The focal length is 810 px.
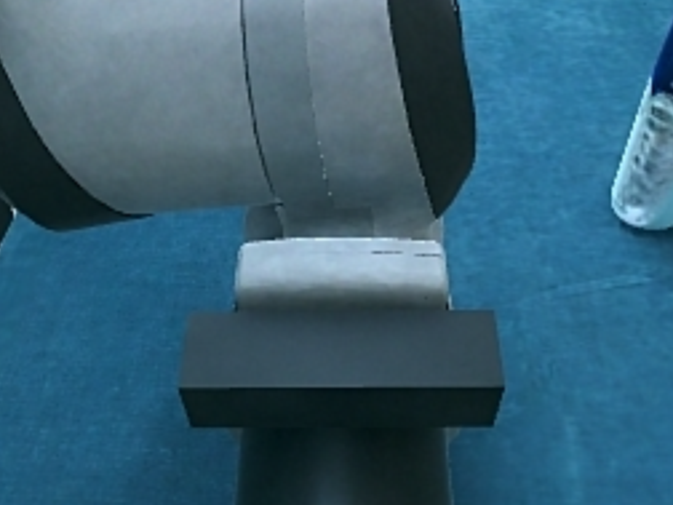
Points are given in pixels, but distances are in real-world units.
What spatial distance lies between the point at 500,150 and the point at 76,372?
1.028 feet

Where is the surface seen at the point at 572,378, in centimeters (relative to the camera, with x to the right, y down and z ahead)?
(12.6, 6.7, 43.1)

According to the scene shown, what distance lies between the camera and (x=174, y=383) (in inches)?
17.00

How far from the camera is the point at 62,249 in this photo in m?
0.499

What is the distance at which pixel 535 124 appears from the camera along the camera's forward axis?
0.580 metres

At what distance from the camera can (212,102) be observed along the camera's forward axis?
250mm

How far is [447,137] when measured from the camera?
270 mm

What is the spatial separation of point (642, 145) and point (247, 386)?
33.3 centimetres

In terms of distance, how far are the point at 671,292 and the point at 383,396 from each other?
30.6 centimetres

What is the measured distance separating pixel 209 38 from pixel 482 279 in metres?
0.277

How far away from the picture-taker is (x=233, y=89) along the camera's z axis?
24.7 cm

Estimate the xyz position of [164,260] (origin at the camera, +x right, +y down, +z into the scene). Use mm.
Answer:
(-105, 4, 492)

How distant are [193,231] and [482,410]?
311 mm

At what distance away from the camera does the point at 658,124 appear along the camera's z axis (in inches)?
17.76

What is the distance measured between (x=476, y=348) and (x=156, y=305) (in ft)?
0.912

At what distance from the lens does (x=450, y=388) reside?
0.733ft

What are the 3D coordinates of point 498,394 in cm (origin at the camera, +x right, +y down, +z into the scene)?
(4.5, 3.9, 22.6)

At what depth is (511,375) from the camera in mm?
433
